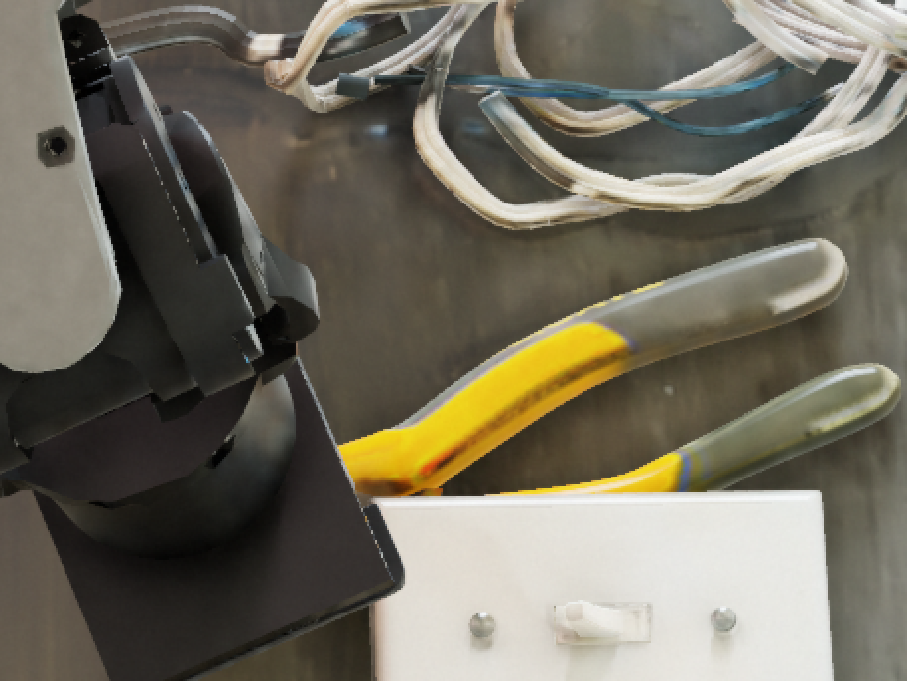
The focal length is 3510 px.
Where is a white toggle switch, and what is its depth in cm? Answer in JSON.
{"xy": [630, 624], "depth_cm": 87.7}
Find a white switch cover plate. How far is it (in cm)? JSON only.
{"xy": [467, 678], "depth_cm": 87.3}
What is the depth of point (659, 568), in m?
0.882
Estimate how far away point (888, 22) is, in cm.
90.7
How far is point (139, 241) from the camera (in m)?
0.625
